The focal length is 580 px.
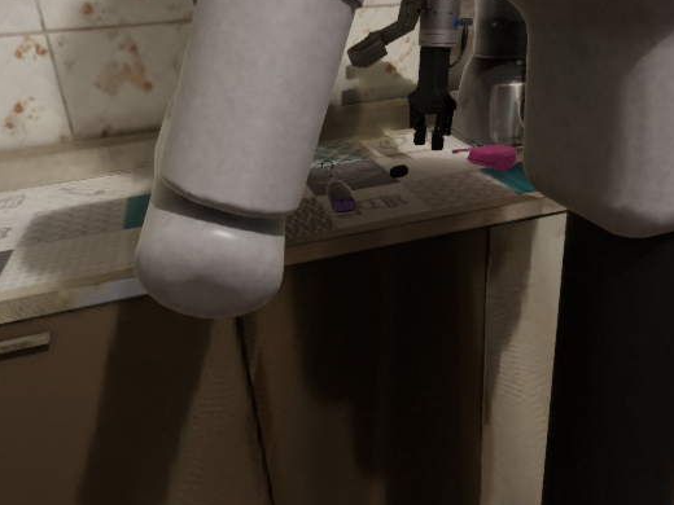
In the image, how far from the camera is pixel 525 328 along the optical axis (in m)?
0.875

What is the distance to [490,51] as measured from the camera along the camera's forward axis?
38.32 inches

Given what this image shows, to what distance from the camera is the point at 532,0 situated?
38.7 centimetres

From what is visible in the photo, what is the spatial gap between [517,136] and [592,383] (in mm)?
579

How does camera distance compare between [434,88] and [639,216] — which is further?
[434,88]

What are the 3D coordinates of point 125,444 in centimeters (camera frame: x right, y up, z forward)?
(-27.1, -24.7, 76.4)

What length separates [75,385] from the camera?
71.1 centimetres

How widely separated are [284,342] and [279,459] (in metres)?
0.197

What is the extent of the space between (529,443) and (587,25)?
81.1cm

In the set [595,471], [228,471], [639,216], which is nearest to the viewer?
[639,216]

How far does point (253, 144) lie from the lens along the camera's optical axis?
30.2 centimetres

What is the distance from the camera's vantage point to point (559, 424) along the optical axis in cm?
54.3

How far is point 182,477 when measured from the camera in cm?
81.0

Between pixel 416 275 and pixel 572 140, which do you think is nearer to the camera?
pixel 572 140

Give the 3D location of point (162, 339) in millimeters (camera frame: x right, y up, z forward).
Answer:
(-211, -106, 717)

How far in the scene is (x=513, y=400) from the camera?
93.3cm

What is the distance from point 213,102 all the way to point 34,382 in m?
0.541
